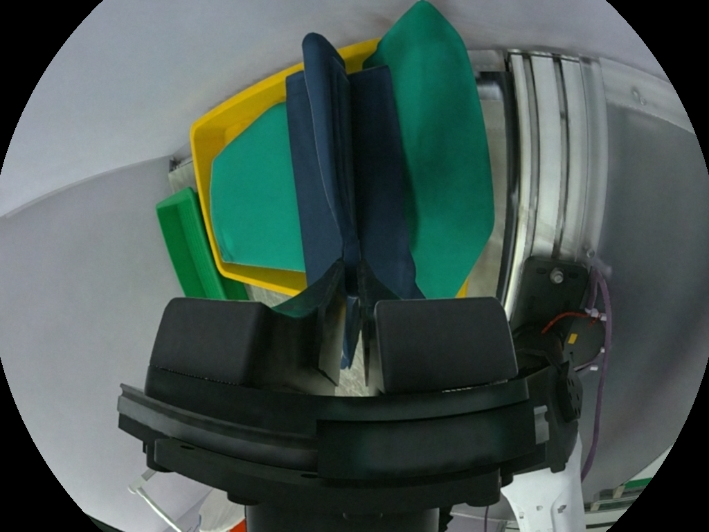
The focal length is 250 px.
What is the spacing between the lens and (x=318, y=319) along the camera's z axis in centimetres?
7.5

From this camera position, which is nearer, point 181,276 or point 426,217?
point 426,217

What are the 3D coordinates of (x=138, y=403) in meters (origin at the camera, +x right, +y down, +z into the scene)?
(-0.042, 0.027, 0.031)

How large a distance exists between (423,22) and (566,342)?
0.328 meters

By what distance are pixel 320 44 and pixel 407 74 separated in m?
0.059

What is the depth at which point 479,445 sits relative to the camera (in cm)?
2.3

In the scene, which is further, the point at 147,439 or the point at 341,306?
the point at 341,306

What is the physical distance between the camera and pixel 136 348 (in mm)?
477

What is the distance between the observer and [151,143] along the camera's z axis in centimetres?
34.3

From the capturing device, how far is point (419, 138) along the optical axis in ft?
0.480

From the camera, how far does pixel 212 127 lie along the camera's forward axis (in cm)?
30.0

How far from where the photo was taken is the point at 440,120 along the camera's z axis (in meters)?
0.132

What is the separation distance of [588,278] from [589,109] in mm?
160

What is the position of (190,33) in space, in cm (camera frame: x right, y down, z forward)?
(-11.6, -16.4, 9.6)

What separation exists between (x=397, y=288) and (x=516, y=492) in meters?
0.205

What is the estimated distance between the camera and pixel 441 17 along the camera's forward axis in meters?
0.089

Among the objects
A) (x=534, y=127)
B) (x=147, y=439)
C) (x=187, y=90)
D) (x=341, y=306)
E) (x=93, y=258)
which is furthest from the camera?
(x=93, y=258)

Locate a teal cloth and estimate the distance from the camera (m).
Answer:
(440, 53), 0.104 m
